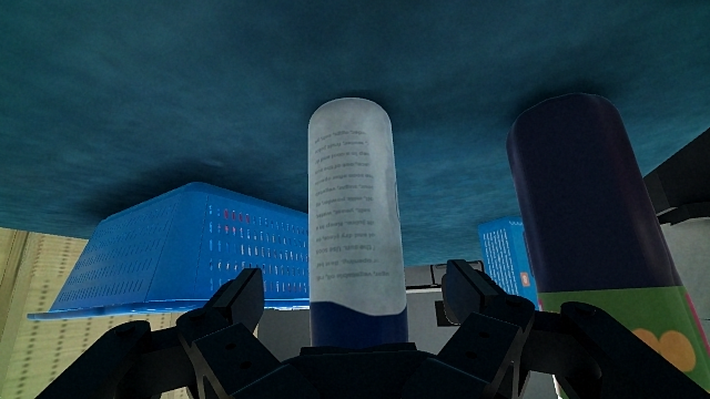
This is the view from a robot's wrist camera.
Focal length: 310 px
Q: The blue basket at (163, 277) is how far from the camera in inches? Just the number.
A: 8.7
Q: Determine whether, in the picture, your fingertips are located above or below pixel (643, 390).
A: above
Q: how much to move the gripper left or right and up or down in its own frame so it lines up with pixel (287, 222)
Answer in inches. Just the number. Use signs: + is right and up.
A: (-2.7, -0.8)
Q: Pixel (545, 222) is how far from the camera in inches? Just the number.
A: 6.4
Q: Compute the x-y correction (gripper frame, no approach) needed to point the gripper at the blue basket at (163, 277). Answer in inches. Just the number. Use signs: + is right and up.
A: (-5.3, -1.2)
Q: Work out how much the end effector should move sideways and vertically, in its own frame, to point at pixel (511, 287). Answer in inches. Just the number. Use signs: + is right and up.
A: (8.6, -5.1)
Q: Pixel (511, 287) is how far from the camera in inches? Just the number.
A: 16.7
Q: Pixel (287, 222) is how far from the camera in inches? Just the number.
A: 13.4
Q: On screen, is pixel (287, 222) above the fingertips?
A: yes
